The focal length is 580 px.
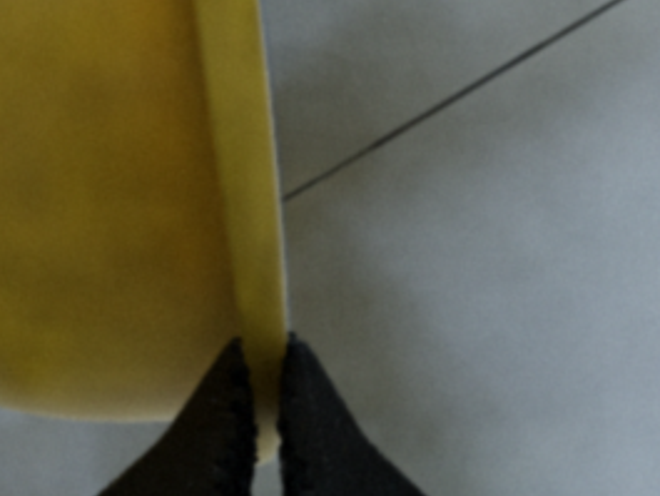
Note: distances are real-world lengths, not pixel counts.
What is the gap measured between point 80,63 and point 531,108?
237mm

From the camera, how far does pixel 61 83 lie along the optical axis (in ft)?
0.22

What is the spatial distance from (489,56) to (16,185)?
268 mm

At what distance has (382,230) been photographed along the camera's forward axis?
0.901 feet

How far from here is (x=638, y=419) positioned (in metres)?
0.18

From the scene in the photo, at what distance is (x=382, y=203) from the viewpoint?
28.2 cm

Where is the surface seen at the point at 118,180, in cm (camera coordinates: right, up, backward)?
(-3.0, 0.9, -7.6)

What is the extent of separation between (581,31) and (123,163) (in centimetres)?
26.5

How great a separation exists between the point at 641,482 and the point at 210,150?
182 mm

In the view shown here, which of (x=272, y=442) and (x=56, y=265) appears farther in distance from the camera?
(x=272, y=442)

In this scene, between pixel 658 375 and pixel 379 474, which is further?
pixel 658 375

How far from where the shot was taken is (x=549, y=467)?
0.19 meters

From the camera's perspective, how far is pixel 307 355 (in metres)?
0.09

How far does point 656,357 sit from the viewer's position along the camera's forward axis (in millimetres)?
186

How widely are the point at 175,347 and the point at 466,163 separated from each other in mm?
198

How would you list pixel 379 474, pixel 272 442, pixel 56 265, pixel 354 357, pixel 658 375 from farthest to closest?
pixel 354 357
pixel 658 375
pixel 272 442
pixel 56 265
pixel 379 474

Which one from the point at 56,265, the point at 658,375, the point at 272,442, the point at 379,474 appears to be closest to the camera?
the point at 379,474

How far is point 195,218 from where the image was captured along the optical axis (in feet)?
0.27

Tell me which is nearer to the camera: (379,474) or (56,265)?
(379,474)

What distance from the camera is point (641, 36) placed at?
24.3cm

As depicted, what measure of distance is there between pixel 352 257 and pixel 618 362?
133mm

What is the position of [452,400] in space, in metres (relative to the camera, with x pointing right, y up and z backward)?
(0.049, -0.060, -0.220)

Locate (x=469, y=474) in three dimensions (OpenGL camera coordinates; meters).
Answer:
(0.053, -0.086, -0.203)
